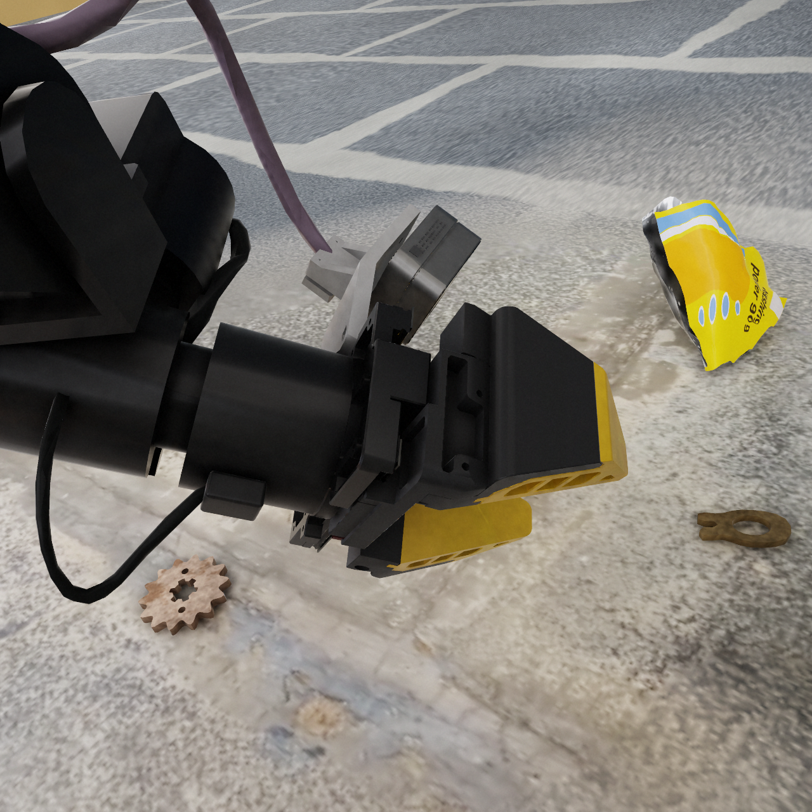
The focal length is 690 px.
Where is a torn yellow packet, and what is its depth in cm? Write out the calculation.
Pixel: (713, 301)
Edges: (666, 197), (753, 347)
Size in pixels = sqrt((753 - 666)^2 + (347 - 197)^2) = 173 px
Actual size ≈ 14.7 cm
Distance = focal length * actual size / size in pixels = 690 * 14.7 / 173 = 58.6 cm
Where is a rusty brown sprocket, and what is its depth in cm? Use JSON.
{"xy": [177, 613], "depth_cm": 43.6}
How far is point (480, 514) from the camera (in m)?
0.291
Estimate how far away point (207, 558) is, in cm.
46.9
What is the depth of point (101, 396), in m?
0.198
